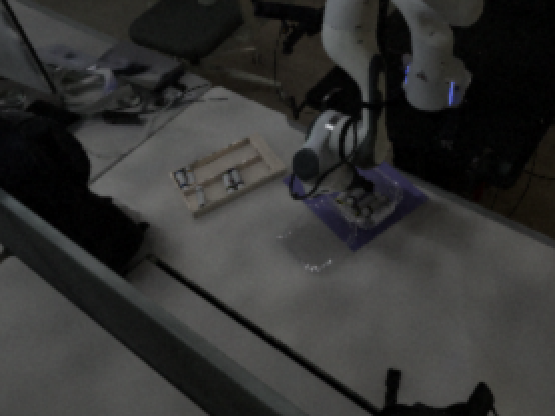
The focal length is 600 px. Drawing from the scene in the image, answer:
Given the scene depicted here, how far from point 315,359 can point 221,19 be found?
6.277ft

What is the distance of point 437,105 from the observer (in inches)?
64.38

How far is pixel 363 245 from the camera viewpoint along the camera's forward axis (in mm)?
1505

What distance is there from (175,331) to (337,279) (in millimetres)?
567

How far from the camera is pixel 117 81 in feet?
6.95

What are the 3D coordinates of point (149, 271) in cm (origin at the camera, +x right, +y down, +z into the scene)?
(-31.4, 15.1, 157.5)

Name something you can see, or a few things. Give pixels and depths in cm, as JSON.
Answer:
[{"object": "clear plastic box", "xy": [307, 247], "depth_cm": 151.9}, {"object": "monitor", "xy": [15, 59], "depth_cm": 192.0}, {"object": "beige compartment tray", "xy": [265, 171], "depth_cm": 172.6}]

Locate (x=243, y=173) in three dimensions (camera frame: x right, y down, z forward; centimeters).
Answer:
(-9.0, -10.7, 173.5)

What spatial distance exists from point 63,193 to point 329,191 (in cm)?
57.8

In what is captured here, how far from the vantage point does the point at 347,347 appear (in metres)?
1.35

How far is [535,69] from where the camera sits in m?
1.74

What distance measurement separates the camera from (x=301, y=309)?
1429 mm

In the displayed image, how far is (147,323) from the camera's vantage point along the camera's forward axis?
1.07 metres

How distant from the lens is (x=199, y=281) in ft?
5.02
